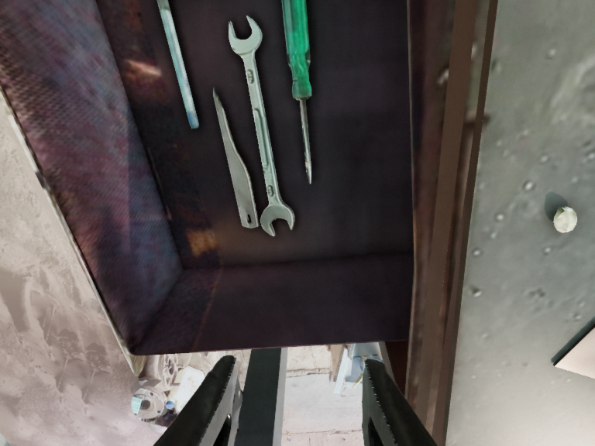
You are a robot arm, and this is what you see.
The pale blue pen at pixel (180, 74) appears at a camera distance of 287 millimetres.
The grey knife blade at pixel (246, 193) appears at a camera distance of 336 millimetres.
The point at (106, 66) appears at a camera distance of 280 millimetres.
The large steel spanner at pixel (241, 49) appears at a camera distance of 278 millimetres.
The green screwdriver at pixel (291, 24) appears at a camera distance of 259 millimetres.
